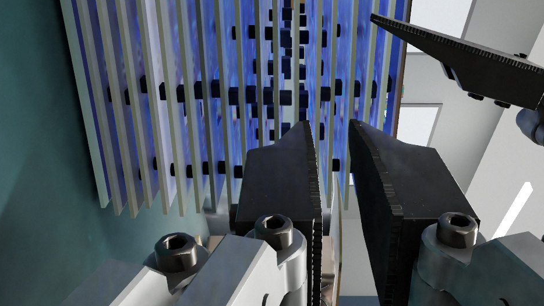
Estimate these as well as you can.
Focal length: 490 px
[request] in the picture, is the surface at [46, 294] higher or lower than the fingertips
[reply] Lower
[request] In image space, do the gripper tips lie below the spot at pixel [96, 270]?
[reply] No
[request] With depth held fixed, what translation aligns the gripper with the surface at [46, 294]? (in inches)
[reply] Left: 3.7 inches, down: 2.5 inches
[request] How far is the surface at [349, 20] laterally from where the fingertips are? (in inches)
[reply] Right: 0.5 inches
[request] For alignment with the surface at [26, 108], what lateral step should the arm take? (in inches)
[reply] Left: 3.7 inches
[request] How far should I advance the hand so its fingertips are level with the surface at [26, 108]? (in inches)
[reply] 0.8 inches
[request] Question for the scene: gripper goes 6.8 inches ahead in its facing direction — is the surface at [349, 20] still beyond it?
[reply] No
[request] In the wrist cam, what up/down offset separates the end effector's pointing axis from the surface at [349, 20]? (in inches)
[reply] Up: 0.7 inches
